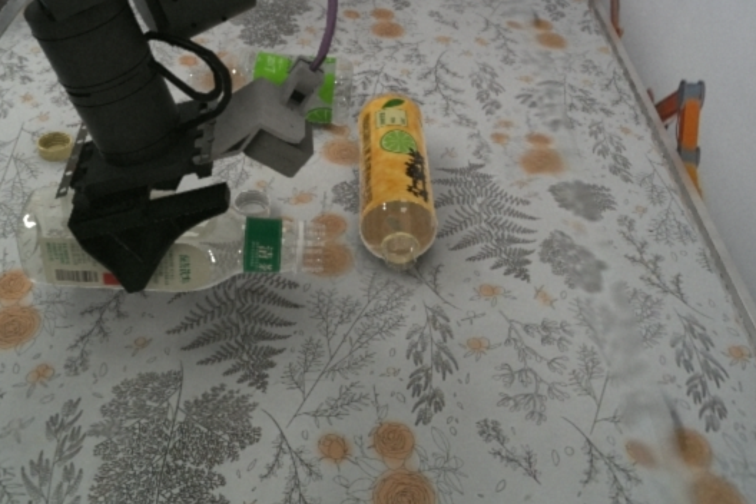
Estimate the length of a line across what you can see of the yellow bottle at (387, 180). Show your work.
True size ≈ 6.0 cm
Edges: (359, 181), (430, 180)
Size in pixels = √((430 − 359)² + (181 − 180)²) = 71 px
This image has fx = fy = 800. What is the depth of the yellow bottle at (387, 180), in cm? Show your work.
Depth = focal length × true size ÷ size in pixels = 800 × 6.0 ÷ 71 = 67.6 cm
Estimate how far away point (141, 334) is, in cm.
58.3
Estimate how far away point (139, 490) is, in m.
0.490
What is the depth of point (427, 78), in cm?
90.1
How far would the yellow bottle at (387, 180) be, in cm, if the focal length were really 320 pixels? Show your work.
Depth = focal length × true size ÷ size in pixels = 320 × 6.0 ÷ 71 = 27.0 cm
